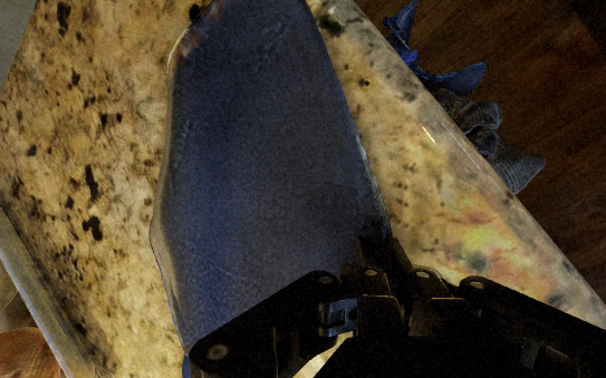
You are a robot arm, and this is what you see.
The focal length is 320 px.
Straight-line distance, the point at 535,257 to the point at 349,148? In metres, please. 0.101 m
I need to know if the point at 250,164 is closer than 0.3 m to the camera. yes
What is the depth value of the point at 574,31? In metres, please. 0.811 m
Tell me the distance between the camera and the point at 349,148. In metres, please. 0.168 m
